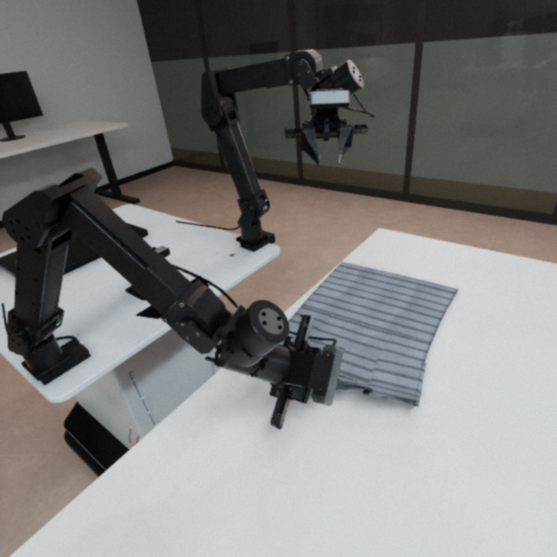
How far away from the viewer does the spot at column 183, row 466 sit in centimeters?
Looks like 57.5 cm.
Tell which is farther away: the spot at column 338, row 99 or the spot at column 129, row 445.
I think the spot at column 129, row 445.
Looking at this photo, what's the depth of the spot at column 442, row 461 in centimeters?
It's 54.7 cm away.
